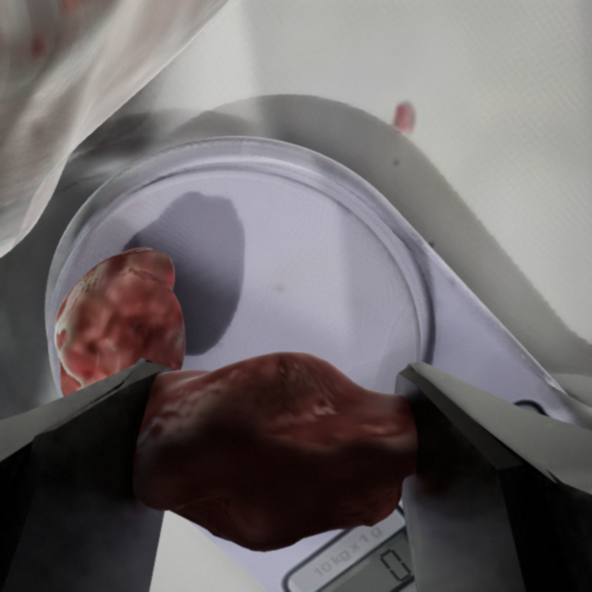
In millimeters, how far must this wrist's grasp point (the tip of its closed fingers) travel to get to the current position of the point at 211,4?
135

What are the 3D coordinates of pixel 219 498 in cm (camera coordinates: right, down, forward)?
(-1.1, 2.8, 9.7)

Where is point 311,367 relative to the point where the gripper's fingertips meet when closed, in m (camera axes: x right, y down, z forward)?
(0.005, 0.000, -0.015)

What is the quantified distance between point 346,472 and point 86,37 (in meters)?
0.23

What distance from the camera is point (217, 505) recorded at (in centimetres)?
9.7

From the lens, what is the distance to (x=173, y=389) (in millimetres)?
95

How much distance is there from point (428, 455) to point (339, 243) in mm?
178

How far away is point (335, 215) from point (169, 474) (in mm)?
178

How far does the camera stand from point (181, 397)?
0.09 m

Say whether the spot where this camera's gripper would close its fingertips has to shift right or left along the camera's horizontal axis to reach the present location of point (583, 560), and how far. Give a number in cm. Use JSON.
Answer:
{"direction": "right", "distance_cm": 2.2}

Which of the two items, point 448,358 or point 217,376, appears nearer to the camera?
point 217,376

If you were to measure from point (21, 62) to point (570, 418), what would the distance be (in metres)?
0.26

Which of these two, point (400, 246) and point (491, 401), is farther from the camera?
point (400, 246)

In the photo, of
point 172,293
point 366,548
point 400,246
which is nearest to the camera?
point 172,293

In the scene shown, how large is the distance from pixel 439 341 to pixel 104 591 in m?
0.22

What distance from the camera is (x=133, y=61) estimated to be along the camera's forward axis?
0.22m

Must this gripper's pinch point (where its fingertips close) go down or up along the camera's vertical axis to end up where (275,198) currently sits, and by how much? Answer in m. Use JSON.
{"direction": "up", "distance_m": 0.046}

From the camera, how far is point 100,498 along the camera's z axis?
7.6 cm

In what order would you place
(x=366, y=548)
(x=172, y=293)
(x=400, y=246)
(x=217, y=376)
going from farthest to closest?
(x=366, y=548) → (x=400, y=246) → (x=172, y=293) → (x=217, y=376)

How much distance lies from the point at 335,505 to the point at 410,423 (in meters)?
0.01

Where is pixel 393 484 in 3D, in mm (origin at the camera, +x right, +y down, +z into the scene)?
(13, 26, 96)

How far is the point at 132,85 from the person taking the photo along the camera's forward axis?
21.1cm

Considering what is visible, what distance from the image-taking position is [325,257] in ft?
0.86

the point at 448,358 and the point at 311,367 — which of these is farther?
the point at 448,358

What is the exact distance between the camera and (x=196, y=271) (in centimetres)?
26.5

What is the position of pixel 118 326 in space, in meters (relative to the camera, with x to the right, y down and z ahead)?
(-0.058, 0.010, 0.230)

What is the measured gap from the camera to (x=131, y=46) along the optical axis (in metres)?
0.23
